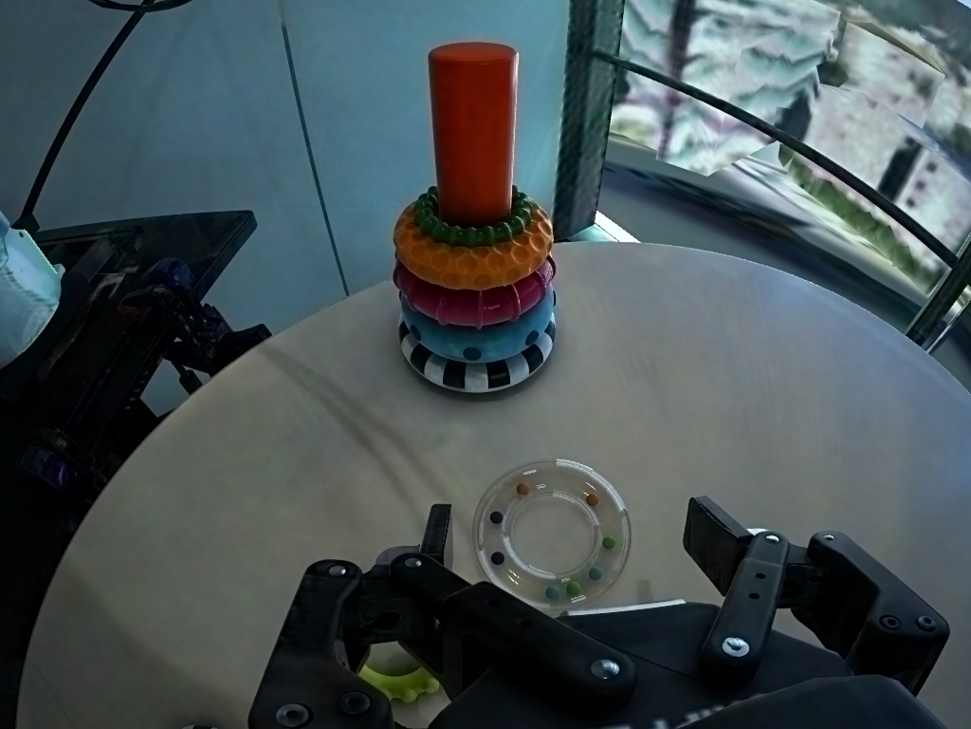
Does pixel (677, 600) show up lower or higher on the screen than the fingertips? lower
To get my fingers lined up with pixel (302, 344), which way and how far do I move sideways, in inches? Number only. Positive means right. -6
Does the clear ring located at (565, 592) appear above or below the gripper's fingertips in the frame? below
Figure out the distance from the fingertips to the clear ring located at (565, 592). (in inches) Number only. 2
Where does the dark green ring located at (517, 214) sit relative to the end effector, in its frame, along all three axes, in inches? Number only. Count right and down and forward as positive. -1, -5, +3
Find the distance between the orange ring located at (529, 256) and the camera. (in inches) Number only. 9
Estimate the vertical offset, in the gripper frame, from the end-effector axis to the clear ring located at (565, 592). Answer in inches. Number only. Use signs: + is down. +2
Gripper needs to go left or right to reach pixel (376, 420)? left
